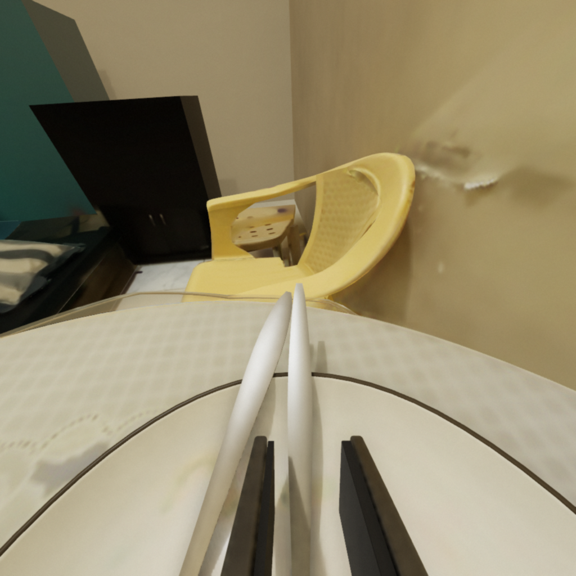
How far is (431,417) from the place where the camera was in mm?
90

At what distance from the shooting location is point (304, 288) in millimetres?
345

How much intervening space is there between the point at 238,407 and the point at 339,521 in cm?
5.8

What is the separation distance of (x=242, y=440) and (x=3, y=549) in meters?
0.07

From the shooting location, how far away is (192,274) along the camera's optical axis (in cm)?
77.3

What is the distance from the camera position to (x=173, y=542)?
0.08 m

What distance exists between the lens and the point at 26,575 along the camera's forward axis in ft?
0.23

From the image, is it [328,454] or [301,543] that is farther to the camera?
[328,454]

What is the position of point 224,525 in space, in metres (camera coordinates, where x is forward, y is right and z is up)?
(0.087, -0.025, -0.093)

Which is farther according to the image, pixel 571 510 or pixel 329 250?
pixel 329 250

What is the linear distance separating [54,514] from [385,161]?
56.6cm

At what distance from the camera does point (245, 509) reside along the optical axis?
5.3 cm

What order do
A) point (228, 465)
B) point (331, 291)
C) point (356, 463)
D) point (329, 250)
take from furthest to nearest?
point (329, 250), point (331, 291), point (228, 465), point (356, 463)

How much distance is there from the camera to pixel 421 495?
0.290 feet

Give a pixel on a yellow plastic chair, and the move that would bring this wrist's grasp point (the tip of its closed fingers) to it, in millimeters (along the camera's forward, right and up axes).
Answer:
(340, 197), offset (547, 139, 317)

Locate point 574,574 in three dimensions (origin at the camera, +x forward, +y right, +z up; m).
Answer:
(0.066, 0.085, -0.085)

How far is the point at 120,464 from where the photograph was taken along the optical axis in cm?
8.6

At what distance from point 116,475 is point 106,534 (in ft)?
0.06
